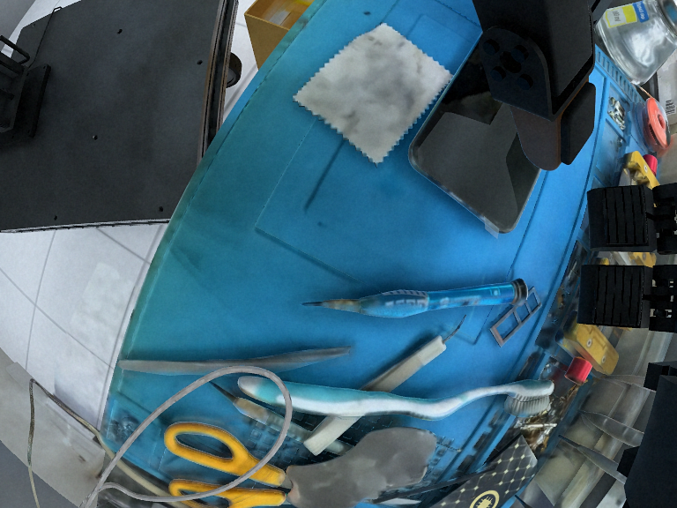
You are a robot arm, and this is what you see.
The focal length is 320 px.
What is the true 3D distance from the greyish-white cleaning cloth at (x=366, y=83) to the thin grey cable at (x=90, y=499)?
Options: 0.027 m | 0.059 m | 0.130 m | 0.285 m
0.285 m
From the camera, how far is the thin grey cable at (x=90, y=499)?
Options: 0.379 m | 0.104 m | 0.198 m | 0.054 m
0.104 m
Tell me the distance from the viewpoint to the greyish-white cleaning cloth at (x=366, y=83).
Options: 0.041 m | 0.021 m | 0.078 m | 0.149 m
0.149 m
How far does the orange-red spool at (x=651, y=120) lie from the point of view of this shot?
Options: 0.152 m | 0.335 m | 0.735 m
0.152 m
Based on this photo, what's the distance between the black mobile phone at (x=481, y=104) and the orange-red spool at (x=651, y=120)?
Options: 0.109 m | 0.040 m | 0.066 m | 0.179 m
0.179 m
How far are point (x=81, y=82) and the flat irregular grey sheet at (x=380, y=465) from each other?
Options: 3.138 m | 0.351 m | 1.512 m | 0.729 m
0.729 m
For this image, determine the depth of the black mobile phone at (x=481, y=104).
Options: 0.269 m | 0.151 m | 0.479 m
0.151 m
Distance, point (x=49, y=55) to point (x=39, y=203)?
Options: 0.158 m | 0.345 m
0.345 m
